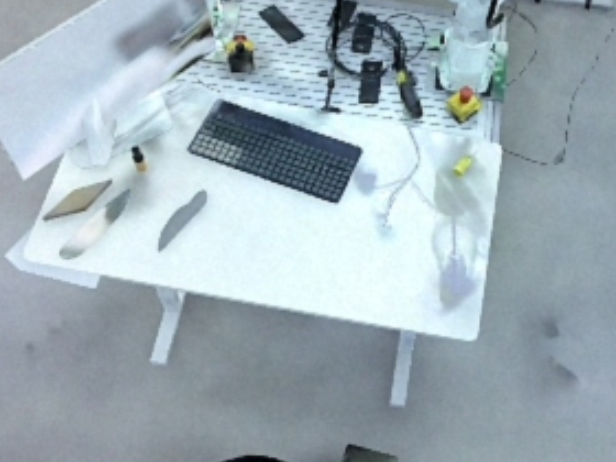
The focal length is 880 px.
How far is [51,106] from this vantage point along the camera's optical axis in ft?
7.088

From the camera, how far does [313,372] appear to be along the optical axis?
2988 millimetres

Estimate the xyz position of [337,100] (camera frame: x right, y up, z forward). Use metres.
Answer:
(0.088, 0.382, 2.592)

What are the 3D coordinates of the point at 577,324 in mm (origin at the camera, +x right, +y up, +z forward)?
(954, -333, 3041)

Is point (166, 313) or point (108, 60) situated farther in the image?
point (166, 313)

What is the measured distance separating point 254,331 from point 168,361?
0.296 m

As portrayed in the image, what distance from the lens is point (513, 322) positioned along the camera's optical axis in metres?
3.053

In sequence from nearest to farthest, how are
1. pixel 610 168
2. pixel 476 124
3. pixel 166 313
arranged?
pixel 476 124, pixel 166 313, pixel 610 168

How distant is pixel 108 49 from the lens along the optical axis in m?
2.169

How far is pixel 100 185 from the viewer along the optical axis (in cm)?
234.3

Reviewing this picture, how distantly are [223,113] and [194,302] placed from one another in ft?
2.912

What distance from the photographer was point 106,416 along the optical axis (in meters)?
2.941

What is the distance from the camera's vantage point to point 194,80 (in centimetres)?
263.0

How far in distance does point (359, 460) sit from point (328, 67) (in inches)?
47.68

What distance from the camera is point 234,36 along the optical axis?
270.7 cm

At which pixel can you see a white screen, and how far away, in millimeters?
[111, 51], 2179 millimeters

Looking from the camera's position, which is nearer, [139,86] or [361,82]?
[139,86]

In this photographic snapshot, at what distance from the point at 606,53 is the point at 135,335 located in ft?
7.253

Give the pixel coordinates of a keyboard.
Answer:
(315,152)
